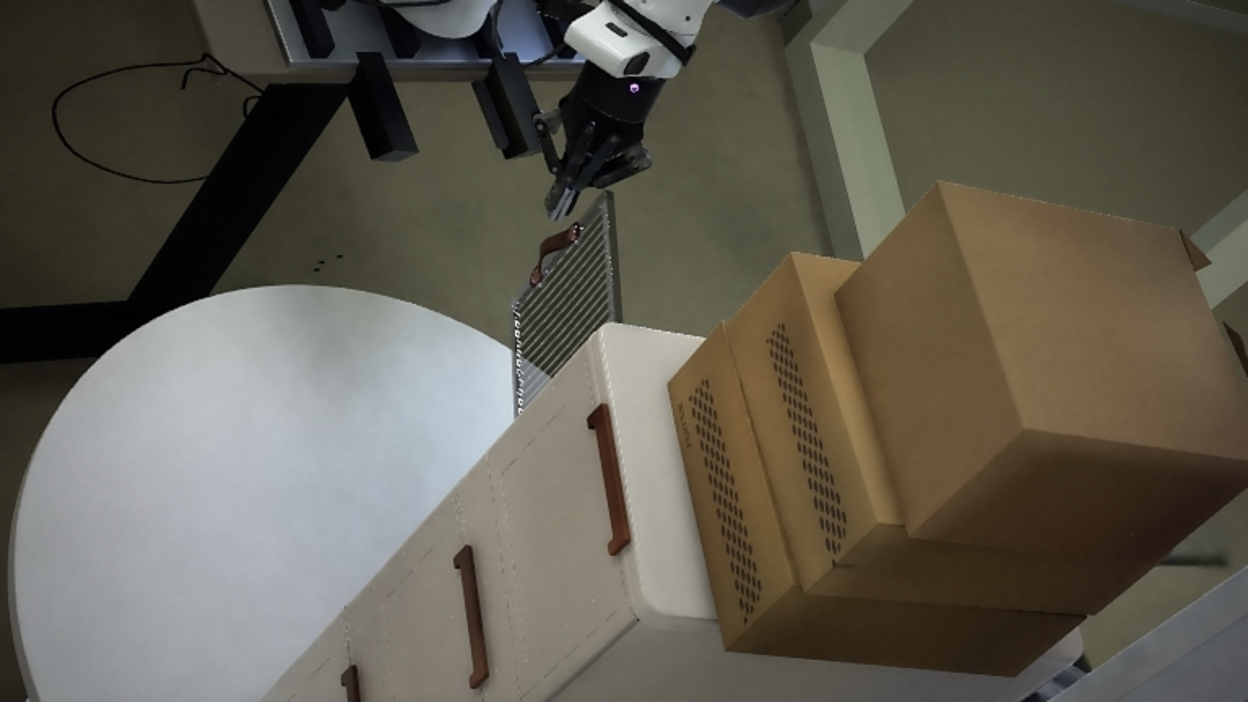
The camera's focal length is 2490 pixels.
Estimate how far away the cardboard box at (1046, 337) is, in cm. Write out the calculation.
Actual size ~ 28.0 cm
Edges: (1022, 550), (1061, 206)
Size in pixels = sqrt((1061 - 1022)**2 + (550 - 206)**2) = 346 px
Distance from the camera = focal length * actual size / size in pixels = 2490 * 28.0 / 346 = 201.5 cm
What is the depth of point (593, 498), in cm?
217.1
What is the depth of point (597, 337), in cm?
221.0
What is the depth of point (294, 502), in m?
2.971
